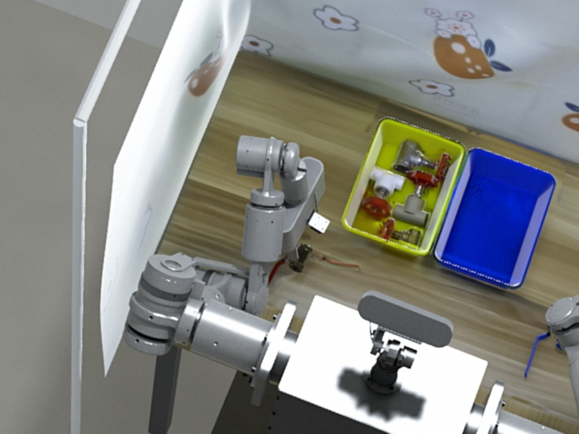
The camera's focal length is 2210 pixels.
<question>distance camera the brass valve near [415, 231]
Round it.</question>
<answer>4.3m.</answer>
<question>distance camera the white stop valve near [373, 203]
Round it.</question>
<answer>4.3m.</answer>
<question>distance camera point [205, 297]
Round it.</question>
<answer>3.9m.</answer>
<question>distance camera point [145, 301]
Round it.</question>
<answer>3.7m.</answer>
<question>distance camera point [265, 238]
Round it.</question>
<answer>3.9m.</answer>
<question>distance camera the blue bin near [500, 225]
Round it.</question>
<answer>4.3m.</answer>
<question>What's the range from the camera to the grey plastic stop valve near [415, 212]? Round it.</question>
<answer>4.3m.</answer>
